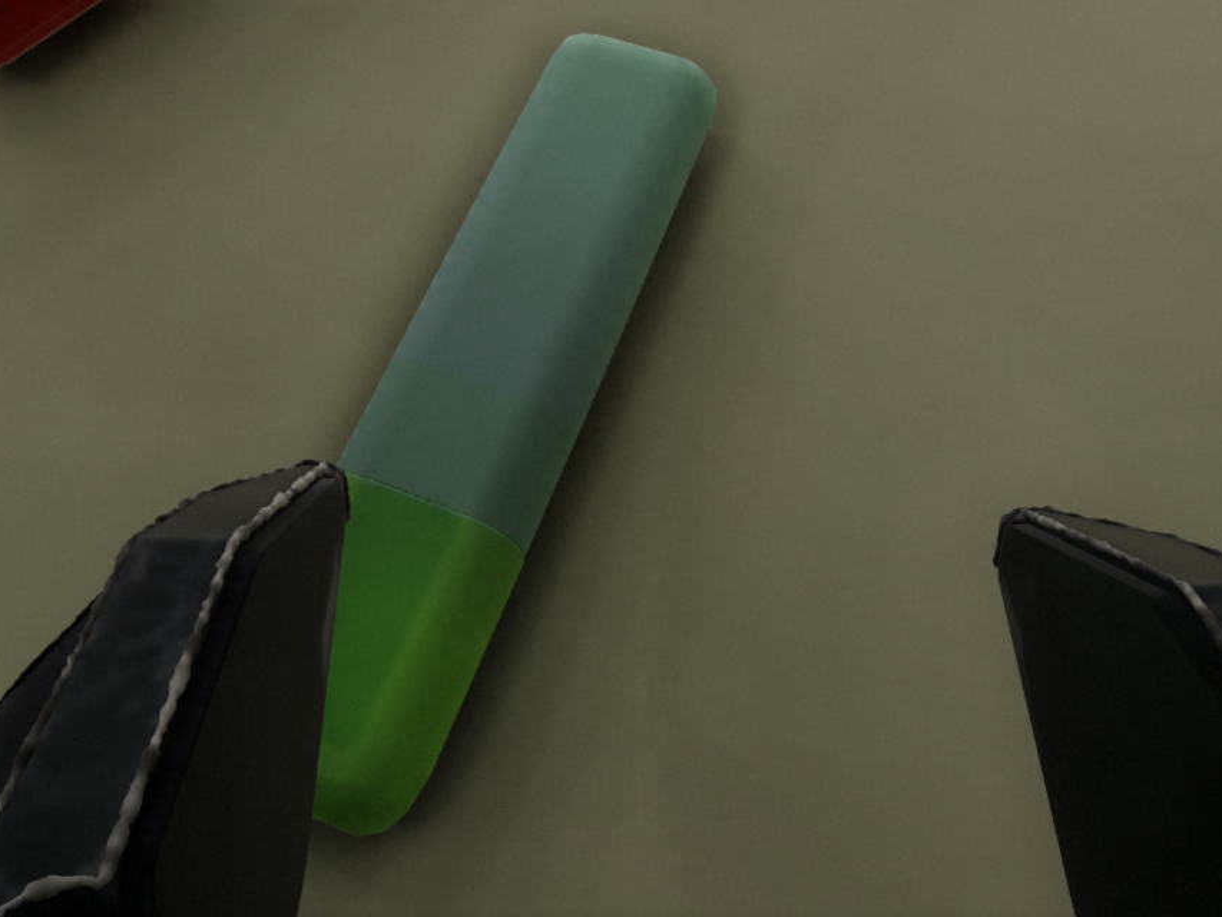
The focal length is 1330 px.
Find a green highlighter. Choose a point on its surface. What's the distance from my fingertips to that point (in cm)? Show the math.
Where the fingertips would meet: pixel (663, 544), depth ≈ 10.9 cm
Green highlighter: pixel (609, 133), depth ≈ 17.9 cm
Ahead = object depth - fingertip depth = 17.9 - 10.9 = 7.0 cm
Right of the fingertips ≈ -0.2 cm
Down from the fingertips ≈ -5.1 cm
Total distance = √(ahead² + right² + down²) = √(7.0² + (-0.2)² + (-5.1)²) = 8.7 cm
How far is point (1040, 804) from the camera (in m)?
0.155
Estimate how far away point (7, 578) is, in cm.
17.7
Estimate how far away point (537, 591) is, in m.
0.170
